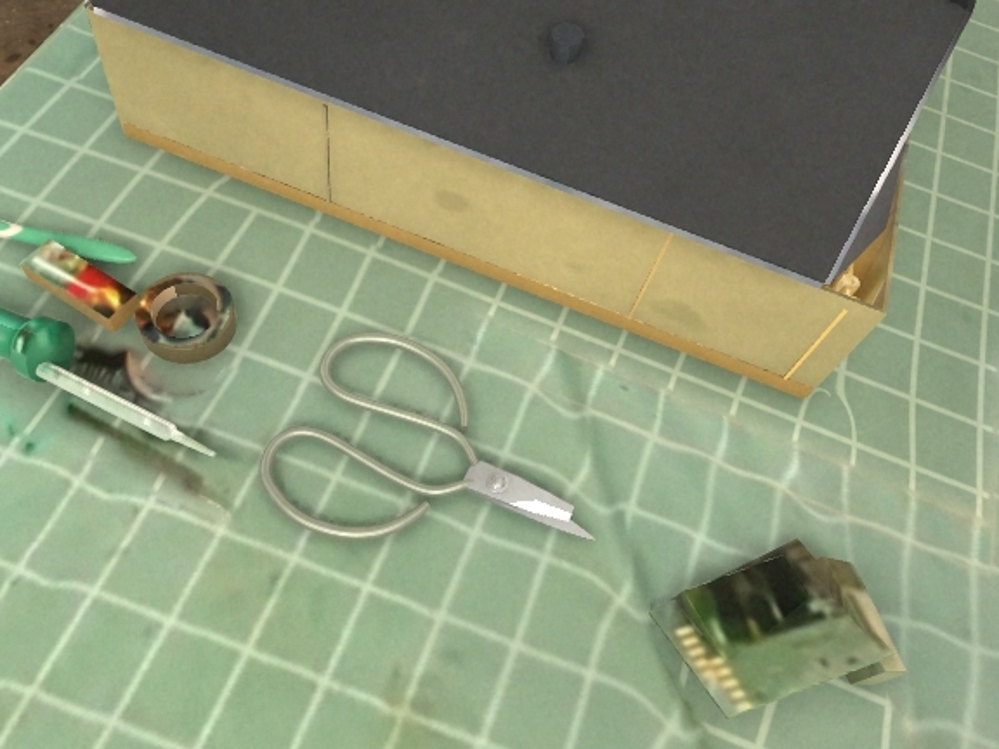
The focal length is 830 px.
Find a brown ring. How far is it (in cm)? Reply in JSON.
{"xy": [188, 325], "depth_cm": 51.7}
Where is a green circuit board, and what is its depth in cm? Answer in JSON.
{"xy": [727, 633], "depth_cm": 44.9}
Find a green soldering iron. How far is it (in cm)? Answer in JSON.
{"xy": [25, 345], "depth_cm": 46.0}
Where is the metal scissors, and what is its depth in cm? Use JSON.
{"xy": [477, 482], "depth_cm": 48.8}
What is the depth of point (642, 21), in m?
0.448
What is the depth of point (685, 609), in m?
0.463
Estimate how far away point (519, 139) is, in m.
0.449
